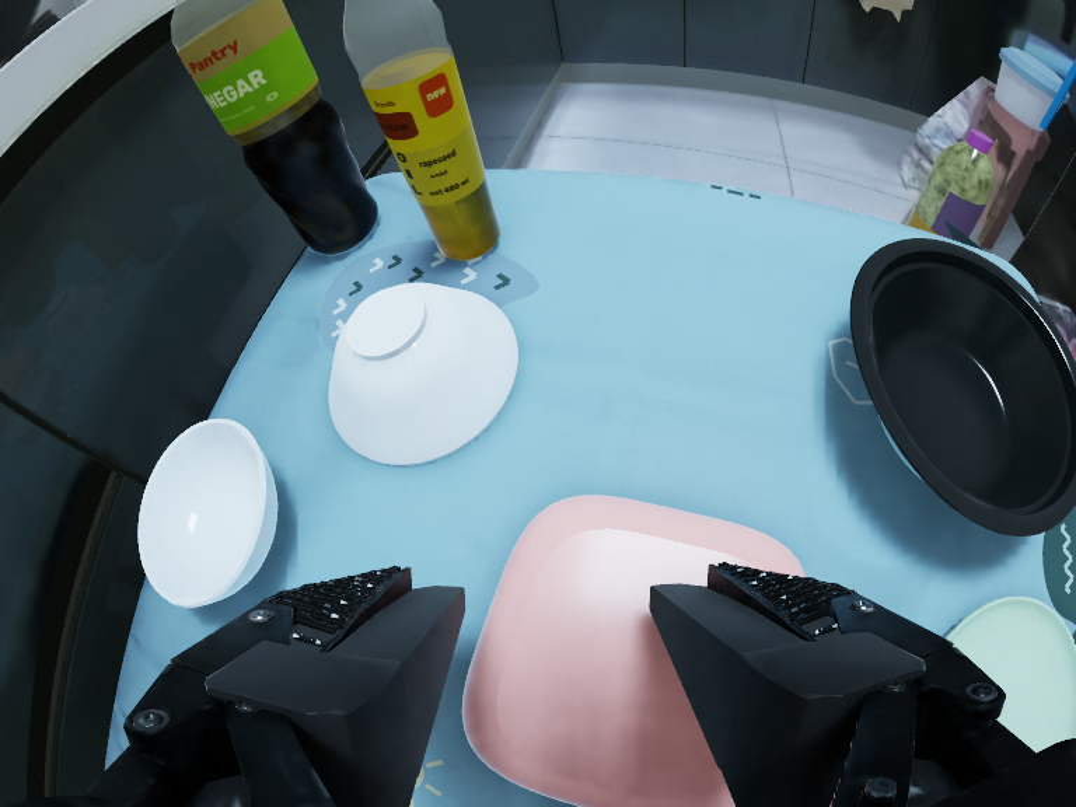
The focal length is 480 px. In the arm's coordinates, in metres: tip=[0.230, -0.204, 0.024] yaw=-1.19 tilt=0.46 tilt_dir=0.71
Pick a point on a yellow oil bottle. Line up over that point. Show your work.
Yellow oil bottle: at (437, 143)
Where the gripper would land: (565, 599)
Error right in the picture ≈ -0.050 m
Error up in the picture ≈ 0.195 m
Picture right, in the arm's axes = (cos(yaw), sin(yaw)) = (cos(-1.19), sin(-1.19)) = (0.372, -0.928)
Picture up, in the arm's axes = (-sin(yaw), cos(yaw)) = (0.928, 0.372)
Move = error right * picture right + error up * picture up = -0.050 * (0.372, -0.928) + 0.195 * (0.928, 0.372) = (0.162, 0.119) m
Target = tip + move = (0.230, -0.204) + (0.162, 0.119) = (0.392, -0.085) m
Distance to move = sqrt(0.162^2 + 0.119^2) = 0.201 m
Lined up before the move (within 0.02 m)? 0.201 >= 0.02, so no
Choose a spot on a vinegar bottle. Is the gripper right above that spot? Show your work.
Vinegar bottle: at (331, 217)
Where the gripper would land: (565, 599)
Error right in the picture ≈ -0.148 m
Error up in the picture ≈ 0.226 m
Picture right, in the arm's axes = (cos(yaw), sin(yaw)) = (cos(-1.19), sin(-1.19)) = (0.372, -0.928)
Picture up, in the arm's axes = (-sin(yaw), cos(yaw)) = (0.928, 0.372)
Move = error right * picture right + error up * picture up = -0.148 * (0.372, -0.928) + 0.226 * (0.928, 0.372) = (0.155, 0.221) m
Target = tip + move = (0.230, -0.204) + (0.155, 0.221) = (0.385, 0.017) m
Distance to move = sqrt(0.155^2 + 0.221^2) = 0.270 m
Lined up (within 0.02 m)? 0.270 >= 0.02, so no
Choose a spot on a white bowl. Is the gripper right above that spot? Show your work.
White bowl: at (443, 345)
Where the gripper would land: (565, 599)
Error right in the picture ≈ -0.053 m
Error up in the picture ≈ 0.108 m
Picture right, in the arm's axes = (cos(yaw), sin(yaw)) = (cos(-1.19), sin(-1.19)) = (0.372, -0.928)
Picture up, in the arm's axes = (-sin(yaw), cos(yaw)) = (0.928, 0.372)
Move = error right * picture right + error up * picture up = -0.053 * (0.372, -0.928) + 0.108 * (0.928, 0.372) = (0.081, 0.089) m
Target = tip + move = (0.230, -0.204) + (0.081, 0.089) = (0.311, -0.115) m
Distance to move = sqrt(0.081^2 + 0.089^2) = 0.120 m
Lined up (within 0.02 m)? 0.120 >= 0.02, so no
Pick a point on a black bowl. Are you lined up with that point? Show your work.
Black bowl: at (985, 443)
Where the gripper would land: (565, 599)
Error right in the picture ≈ 0.224 m
Error up in the picture ≈ 0.049 m
Picture right, in the arm's axes = (cos(yaw), sin(yaw)) = (cos(-1.19), sin(-1.19)) = (0.372, -0.928)
Picture up, in the arm's axes = (-sin(yaw), cos(yaw)) = (0.928, 0.372)
Move = error right * picture right + error up * picture up = 0.224 * (0.372, -0.928) + 0.049 * (0.928, 0.372) = (0.129, -0.190) m
Target = tip + move = (0.230, -0.204) + (0.129, -0.190) = (0.359, -0.394) m
Distance to move = sqrt(0.129^2 + (-0.190)^2) = 0.230 m
Lined up (within 0.02 m)? 0.230 >= 0.02, so no
